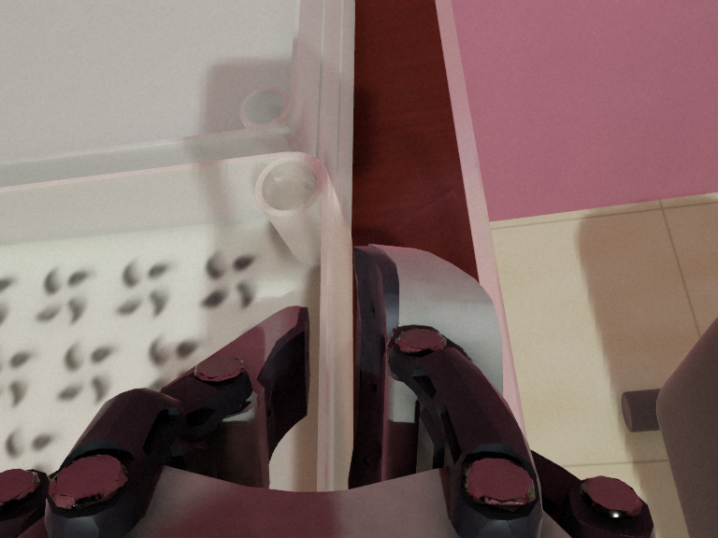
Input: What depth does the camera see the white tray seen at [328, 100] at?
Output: 26.9cm
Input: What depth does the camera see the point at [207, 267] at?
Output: 18.6cm
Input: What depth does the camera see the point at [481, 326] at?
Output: 10.5cm
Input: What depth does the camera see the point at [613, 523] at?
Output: 8.1cm
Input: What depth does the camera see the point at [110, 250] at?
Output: 19.5cm
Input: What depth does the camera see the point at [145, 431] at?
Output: 7.5cm
